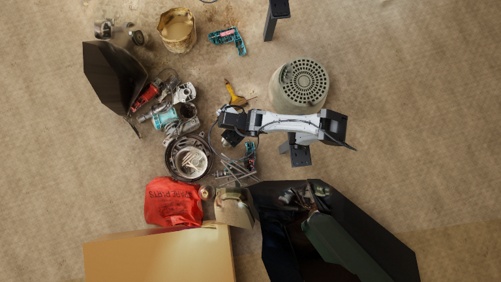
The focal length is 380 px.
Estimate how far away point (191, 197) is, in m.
1.886
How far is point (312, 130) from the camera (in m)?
1.113
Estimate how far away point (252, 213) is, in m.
1.648
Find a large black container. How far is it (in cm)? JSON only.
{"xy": [383, 252], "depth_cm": 181.2}
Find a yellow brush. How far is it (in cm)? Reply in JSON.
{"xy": [237, 100], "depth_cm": 203.8}
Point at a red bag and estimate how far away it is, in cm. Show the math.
Pixel: (168, 196)
Opposite edges: (144, 201), (200, 201)
Size in pixels = 200 - 144 = 56 px
Real size ≈ 28.2 cm
Depth = focal length · real size / size in pixels = 380 · 28.2 / 56 = 191.4 cm
